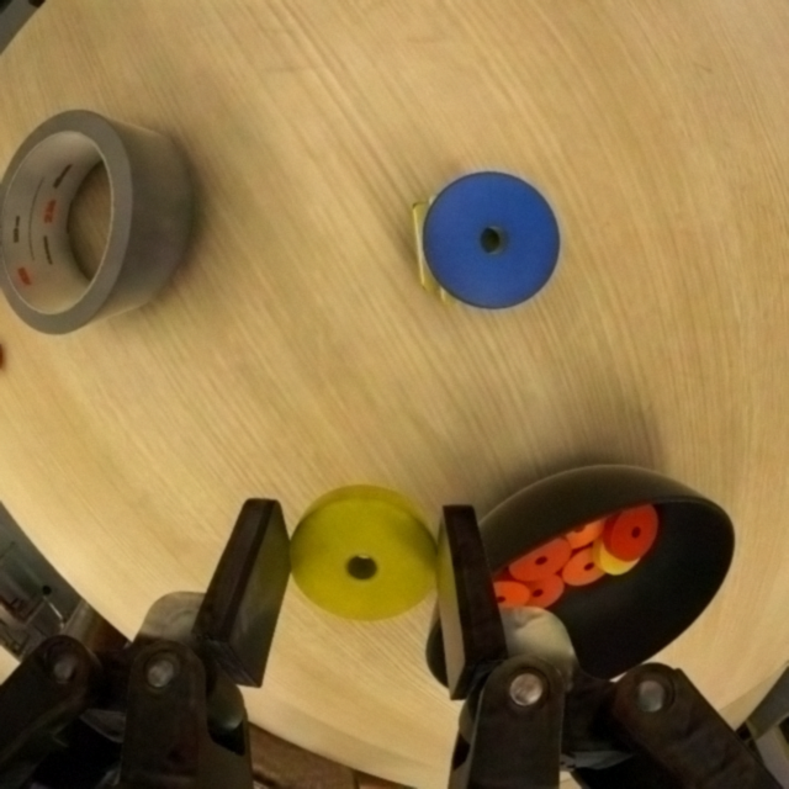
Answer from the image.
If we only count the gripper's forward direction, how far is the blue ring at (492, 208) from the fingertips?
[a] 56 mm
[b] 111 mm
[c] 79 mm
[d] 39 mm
d
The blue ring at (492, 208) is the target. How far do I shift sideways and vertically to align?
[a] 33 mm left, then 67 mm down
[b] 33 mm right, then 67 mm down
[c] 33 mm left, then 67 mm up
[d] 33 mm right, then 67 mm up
d
